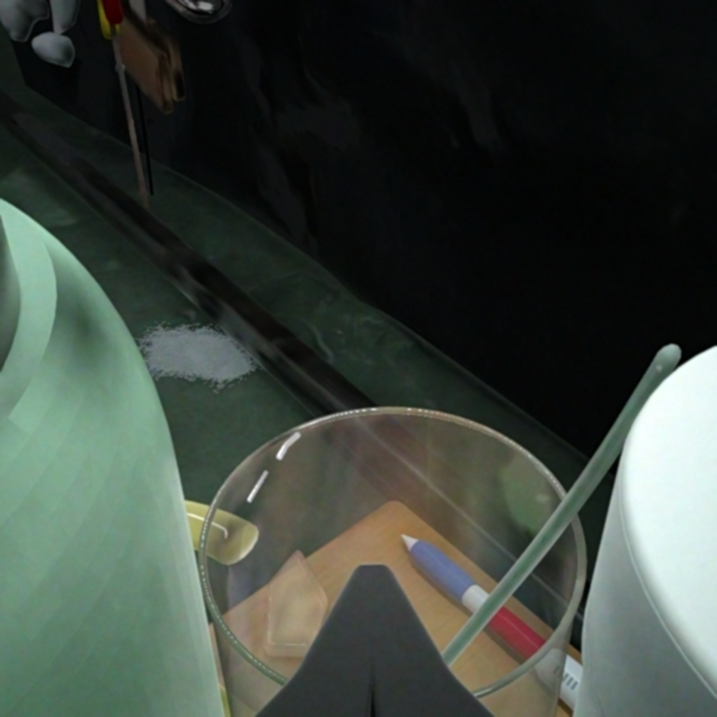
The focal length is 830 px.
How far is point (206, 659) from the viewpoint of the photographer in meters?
0.097

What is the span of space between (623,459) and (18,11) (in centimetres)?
138.6

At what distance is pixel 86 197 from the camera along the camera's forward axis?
1.448m

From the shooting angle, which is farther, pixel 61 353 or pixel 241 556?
pixel 241 556

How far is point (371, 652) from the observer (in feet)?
0.270

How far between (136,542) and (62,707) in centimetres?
1.3

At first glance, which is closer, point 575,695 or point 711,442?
point 711,442

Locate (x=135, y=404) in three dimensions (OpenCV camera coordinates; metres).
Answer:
(-0.020, 0.004, 0.074)

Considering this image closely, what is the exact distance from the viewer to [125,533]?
0.221ft

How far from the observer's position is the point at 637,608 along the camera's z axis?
3.05 inches

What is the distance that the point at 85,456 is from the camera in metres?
0.064

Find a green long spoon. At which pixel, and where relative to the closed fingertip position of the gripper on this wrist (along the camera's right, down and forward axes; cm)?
[651, 381], offset (4.1, -3.0, 0.9)

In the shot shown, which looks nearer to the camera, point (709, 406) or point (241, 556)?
point (709, 406)

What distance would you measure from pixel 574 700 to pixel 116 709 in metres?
0.208

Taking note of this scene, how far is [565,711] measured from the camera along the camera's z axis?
0.818 ft

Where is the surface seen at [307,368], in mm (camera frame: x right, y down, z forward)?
(-63, 12, 1024)

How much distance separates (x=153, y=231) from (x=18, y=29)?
0.358m

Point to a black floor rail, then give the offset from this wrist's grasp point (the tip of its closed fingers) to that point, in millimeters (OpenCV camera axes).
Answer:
(253,326), offset (-141, -76, 986)

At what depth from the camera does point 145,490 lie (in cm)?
7.1
